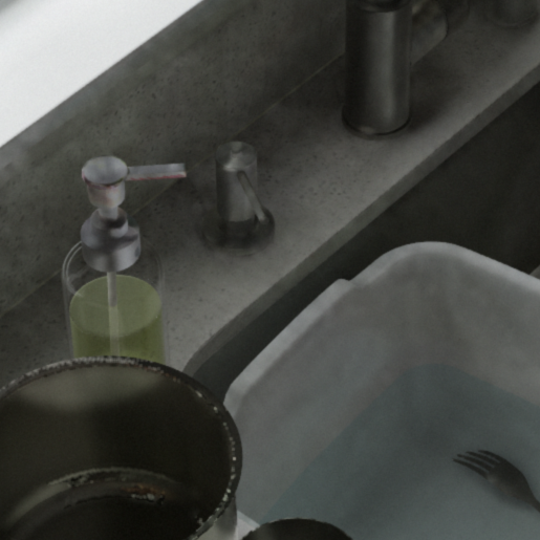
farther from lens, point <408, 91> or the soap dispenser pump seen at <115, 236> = point <408, 91>
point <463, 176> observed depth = 1.81 meters
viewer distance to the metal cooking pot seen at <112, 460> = 1.51 meters
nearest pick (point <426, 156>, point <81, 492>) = point <81, 492>
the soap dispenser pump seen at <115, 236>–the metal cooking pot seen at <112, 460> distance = 0.15 meters
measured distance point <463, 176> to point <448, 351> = 0.14 meters
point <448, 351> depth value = 1.78 meters
